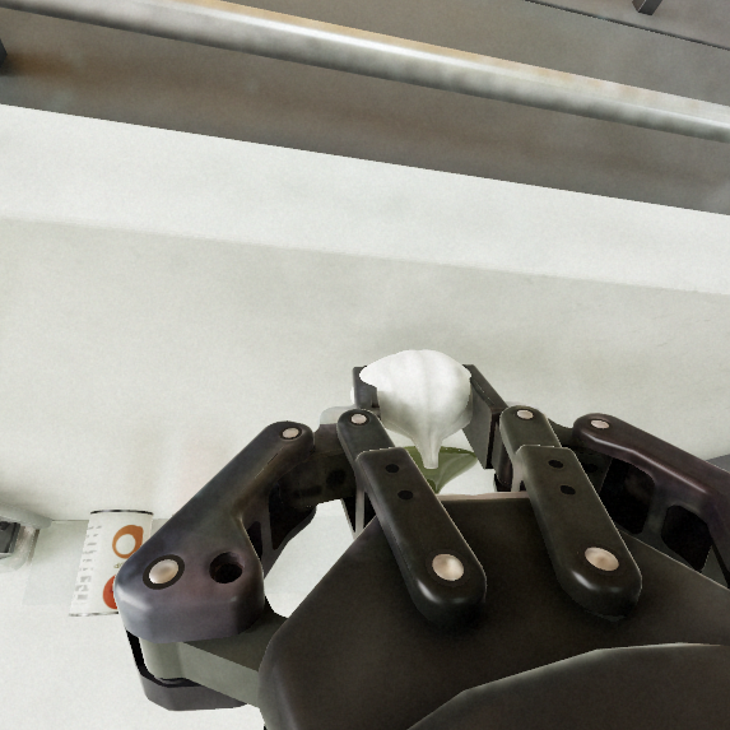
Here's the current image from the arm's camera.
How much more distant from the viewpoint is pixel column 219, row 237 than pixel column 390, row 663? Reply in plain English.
by 0.055 metres
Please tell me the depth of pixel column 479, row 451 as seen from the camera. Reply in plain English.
Somewhere near 0.150 metres.
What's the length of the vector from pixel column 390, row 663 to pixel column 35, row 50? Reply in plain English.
Around 0.215 metres, point to point.
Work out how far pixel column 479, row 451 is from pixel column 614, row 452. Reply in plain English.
It comes to 0.042 metres.
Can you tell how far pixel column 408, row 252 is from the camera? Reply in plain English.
Looks like 0.134 metres.
